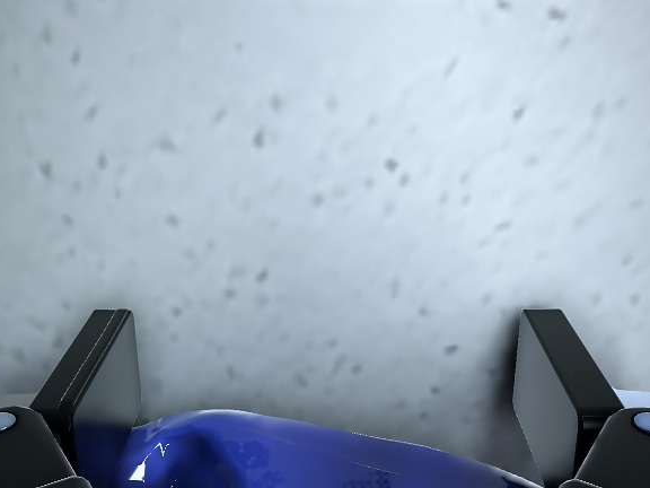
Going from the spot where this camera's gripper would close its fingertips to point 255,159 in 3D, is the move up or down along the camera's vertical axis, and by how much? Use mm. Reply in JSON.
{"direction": "up", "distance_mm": 33}

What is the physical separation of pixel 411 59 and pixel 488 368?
2.42 inches

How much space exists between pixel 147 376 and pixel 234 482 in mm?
30

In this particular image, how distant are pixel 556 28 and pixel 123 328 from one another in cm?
9.0

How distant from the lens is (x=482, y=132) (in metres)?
0.14

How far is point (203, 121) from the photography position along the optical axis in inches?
5.32

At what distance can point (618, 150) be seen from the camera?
0.14 meters

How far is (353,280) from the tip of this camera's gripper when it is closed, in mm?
17

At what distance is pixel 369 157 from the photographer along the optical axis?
138mm

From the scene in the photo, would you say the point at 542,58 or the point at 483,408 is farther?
the point at 483,408

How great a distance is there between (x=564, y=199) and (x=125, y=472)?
9.2cm

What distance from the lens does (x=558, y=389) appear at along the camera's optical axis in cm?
12.1

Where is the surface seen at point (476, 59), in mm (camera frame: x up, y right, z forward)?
(31, 26, 132)

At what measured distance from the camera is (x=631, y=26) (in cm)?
13.0

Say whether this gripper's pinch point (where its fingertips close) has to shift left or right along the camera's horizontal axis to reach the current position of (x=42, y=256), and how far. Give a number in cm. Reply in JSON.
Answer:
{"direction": "left", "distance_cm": 5.2}

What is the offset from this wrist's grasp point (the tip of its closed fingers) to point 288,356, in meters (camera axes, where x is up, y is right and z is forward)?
(-0.003, -0.008, -0.006)

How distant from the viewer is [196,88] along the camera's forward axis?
5.25 inches

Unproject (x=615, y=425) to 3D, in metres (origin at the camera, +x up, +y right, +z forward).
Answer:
(-0.024, 0.038, 0.103)

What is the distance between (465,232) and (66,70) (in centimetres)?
7.5

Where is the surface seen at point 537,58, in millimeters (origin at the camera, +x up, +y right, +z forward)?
(31, 36, 132)

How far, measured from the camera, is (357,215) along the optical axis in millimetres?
141

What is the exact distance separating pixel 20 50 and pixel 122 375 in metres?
0.06

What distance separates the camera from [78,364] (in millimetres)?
125

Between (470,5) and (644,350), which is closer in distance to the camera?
(470,5)
